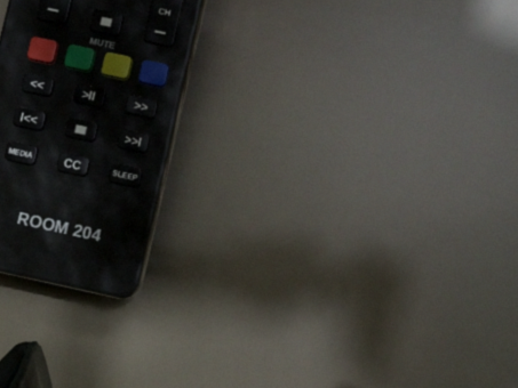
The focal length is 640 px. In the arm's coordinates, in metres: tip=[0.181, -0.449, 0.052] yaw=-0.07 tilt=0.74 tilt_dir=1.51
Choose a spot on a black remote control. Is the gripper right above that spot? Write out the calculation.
Black remote control: pixel (93, 226)
Spot straight below the gripper: (279, 332)
Gap right in the picture ≈ -0.047 m
Gap up in the picture ≈ 0.028 m
Picture right, in the arm's axes = (cos(yaw), sin(yaw)) = (cos(-0.07), sin(-0.07)) = (0.998, -0.070)
Picture up, in the arm's axes = (-sin(yaw), cos(yaw)) = (0.070, 0.998)
Move = gap right × picture right + gap up × picture up = -0.047 × (0.998, -0.070) + 0.028 × (0.070, 0.998) = (-0.045, 0.031) m
New position = tip + move = (0.181, -0.449) + (-0.045, 0.031) = (0.136, -0.418) m
Length of the move = √((-0.045)² + 0.031²) = 0.055 m
Lined up (within 0.02 m)? 0.055 ≥ 0.02, so no
